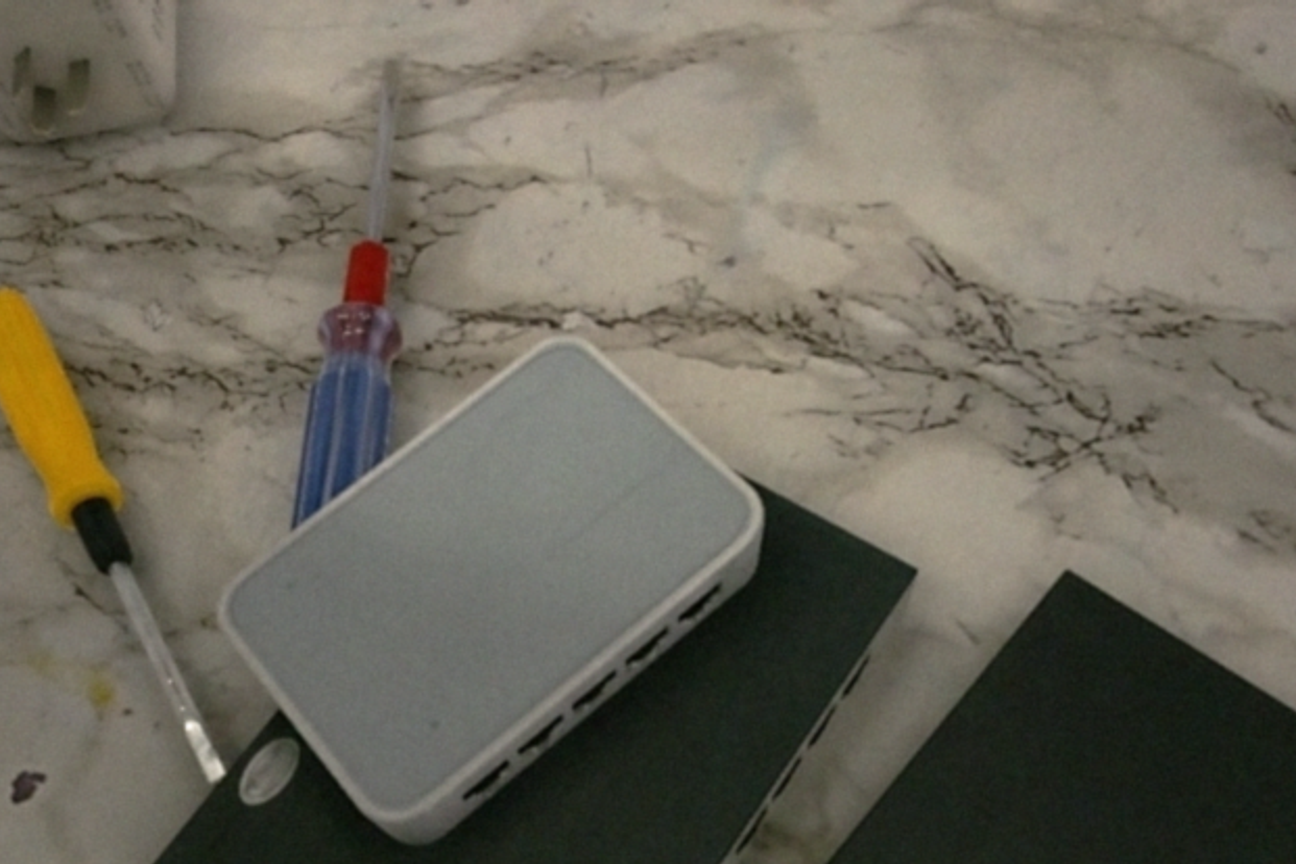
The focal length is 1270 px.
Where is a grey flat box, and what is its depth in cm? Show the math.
Location: (385, 664)
Edge pixels: (302, 736), (680, 421)
Span in pixels = sqrt((680 - 302)^2 + (736 - 421)^2) = 492 px
Real span: about 10.4 cm
Distance = focal length * real span / span in pixels = 1270 * 10.4 / 492 = 26.8 cm
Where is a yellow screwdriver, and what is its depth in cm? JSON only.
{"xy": [11, 360], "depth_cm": 34.9}
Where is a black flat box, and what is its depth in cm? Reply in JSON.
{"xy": [589, 844], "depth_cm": 26.3}
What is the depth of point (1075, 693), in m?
0.260
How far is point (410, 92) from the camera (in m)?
0.395
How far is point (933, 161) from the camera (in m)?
0.353
